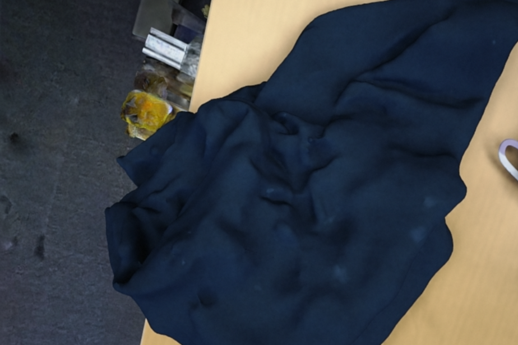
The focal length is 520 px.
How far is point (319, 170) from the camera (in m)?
0.290
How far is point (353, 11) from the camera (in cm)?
32.1
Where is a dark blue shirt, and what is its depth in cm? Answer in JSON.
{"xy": [292, 169], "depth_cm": 29.9}
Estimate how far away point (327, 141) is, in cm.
29.0
